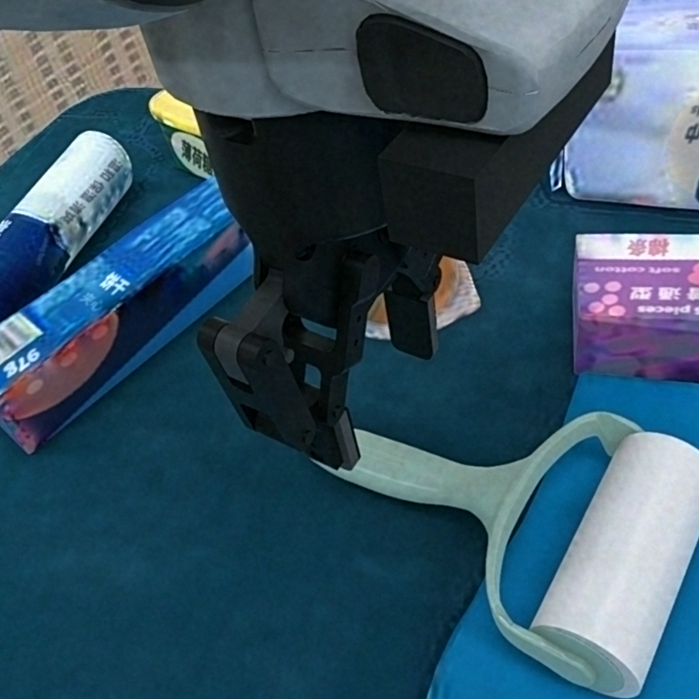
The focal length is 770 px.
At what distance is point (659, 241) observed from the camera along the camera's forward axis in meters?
0.406

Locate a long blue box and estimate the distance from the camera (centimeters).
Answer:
(138, 287), 44.8 centimeters

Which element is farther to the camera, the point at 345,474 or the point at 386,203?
the point at 345,474

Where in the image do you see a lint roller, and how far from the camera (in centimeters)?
(663,517), 30.1 centimeters

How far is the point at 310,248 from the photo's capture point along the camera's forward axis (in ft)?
0.807

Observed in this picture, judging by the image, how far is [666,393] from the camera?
39.1cm

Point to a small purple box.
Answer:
(624, 328)

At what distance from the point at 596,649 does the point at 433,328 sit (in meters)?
0.146

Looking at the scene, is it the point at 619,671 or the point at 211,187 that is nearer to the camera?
the point at 619,671

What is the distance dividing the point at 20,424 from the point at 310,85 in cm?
31.0

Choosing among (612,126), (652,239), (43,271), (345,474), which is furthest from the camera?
(43,271)

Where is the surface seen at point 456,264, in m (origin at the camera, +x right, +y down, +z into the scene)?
(0.065, -0.052, 0.466)

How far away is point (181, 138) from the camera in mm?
579

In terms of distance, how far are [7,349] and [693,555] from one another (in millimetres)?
362

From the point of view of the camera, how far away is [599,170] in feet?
1.596

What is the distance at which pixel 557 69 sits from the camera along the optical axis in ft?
0.536

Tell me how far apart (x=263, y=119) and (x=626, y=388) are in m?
0.267

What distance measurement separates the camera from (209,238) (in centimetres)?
47.1

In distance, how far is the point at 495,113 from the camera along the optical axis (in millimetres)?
168

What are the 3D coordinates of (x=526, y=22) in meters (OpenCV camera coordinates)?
(0.037, -0.069, 0.161)
